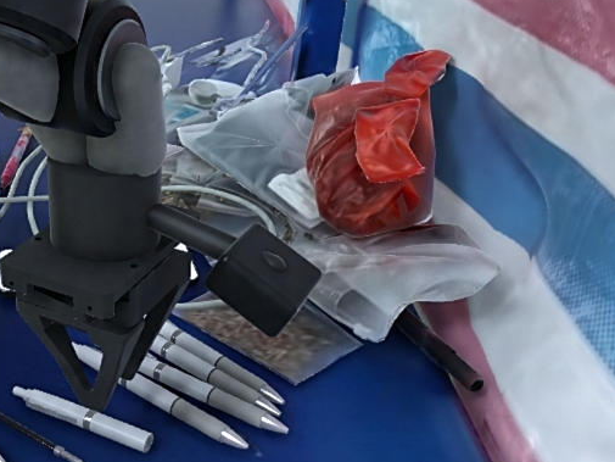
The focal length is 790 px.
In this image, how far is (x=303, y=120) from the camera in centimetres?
73.6

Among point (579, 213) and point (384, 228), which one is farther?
point (384, 228)

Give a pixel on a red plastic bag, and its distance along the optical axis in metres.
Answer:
[389, 139], 0.577 metres

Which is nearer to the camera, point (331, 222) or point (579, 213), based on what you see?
point (579, 213)

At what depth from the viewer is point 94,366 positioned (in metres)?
0.501

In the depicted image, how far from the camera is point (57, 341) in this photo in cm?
40.1

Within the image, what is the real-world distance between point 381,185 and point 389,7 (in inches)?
11.79

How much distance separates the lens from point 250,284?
0.354 meters

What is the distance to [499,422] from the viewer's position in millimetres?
526

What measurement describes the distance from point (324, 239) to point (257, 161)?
0.103m

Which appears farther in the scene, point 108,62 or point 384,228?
point 384,228

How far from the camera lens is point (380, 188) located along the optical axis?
61.0 centimetres

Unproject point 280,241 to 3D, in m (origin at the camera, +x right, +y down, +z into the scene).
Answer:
(-0.014, 0.005, 0.384)

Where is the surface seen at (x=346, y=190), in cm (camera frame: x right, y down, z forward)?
(2.6, -3.0, 62.4)

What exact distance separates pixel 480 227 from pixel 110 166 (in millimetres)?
394

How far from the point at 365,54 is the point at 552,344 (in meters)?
0.442

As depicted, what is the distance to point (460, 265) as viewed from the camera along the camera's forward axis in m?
0.577

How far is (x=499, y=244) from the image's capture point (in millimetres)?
657
